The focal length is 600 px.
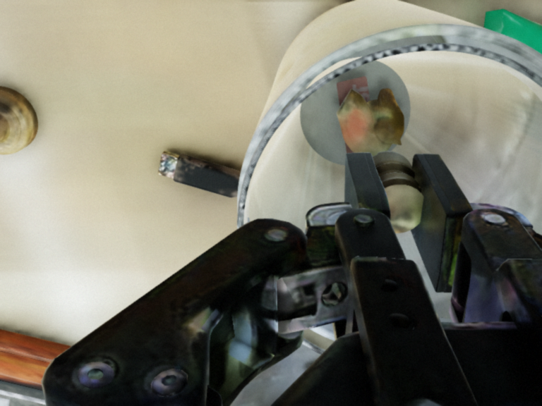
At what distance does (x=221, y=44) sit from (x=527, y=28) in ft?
0.413

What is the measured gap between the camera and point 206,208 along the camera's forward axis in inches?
11.80

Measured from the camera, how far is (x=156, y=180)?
0.963 ft

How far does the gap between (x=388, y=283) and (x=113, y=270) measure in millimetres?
244

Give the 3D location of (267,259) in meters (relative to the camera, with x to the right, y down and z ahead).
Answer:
(-0.001, 0.011, 0.111)

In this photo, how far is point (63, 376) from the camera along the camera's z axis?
0.084 metres

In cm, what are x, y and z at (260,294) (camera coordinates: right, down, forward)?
(-0.2, 1.8, 11.7)

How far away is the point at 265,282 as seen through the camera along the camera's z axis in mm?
115

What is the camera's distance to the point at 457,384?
0.250 ft

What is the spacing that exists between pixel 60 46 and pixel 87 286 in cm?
12.7

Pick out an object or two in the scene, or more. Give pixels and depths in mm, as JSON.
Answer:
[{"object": "black usb cable", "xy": [171, 162], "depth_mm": 283}]

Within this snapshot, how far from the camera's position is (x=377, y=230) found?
120 millimetres

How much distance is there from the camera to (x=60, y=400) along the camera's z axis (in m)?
0.081

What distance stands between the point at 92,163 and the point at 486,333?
23.3 cm

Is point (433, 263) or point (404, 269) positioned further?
point (433, 263)

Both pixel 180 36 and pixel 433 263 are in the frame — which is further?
pixel 180 36

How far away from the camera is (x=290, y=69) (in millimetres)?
180

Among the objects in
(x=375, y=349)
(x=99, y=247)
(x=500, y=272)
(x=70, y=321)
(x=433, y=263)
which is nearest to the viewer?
(x=375, y=349)
